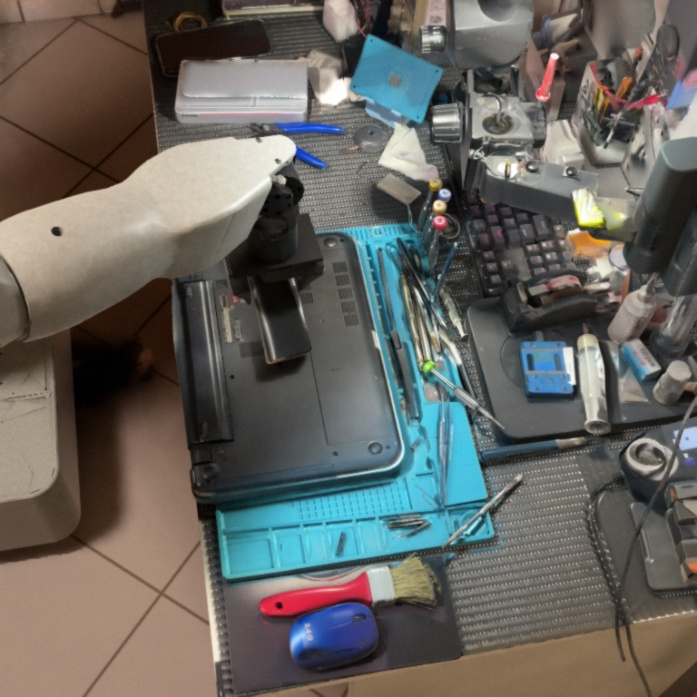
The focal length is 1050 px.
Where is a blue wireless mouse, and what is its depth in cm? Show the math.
Pixel: (309, 642)
Endpoints: (289, 647), (376, 625)
Size in pixels = √((376 - 289)² + (647 - 625)²) = 90 px
Actual size ≈ 9.1 cm
Depth = focal length × actual size / size in pixels = 1050 × 9.1 / 90 = 106.2 cm
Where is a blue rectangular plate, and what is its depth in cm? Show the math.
Pixel: (390, 76)
Endpoints: (355, 68), (430, 102)
Size in pixels = √((430 - 355)² + (102 - 68)²) = 82 px
Actual size ≈ 11.8 cm
Depth = focal length × actual size / size in pixels = 1050 × 11.8 / 82 = 151.1 cm
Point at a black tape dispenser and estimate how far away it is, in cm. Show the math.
Pixel: (565, 296)
Endpoints: (502, 308), (583, 291)
Size in pixels = √((583 - 502)² + (308 - 291)²) = 83 px
Actual size ≈ 9.9 cm
Depth = focal length × actual size / size in pixels = 1050 × 9.9 / 83 = 125.2 cm
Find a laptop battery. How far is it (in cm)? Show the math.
Pixel: (209, 410)
Endpoints: (178, 372), (223, 366)
Size in pixels = √((223 - 178)² + (372 - 366)²) = 45 px
Actual size ≈ 5.3 cm
Depth = focal length × actual size / size in pixels = 1050 × 5.3 / 45 = 123.7 cm
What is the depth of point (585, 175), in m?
1.12
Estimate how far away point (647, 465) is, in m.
1.15
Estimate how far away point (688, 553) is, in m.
1.10
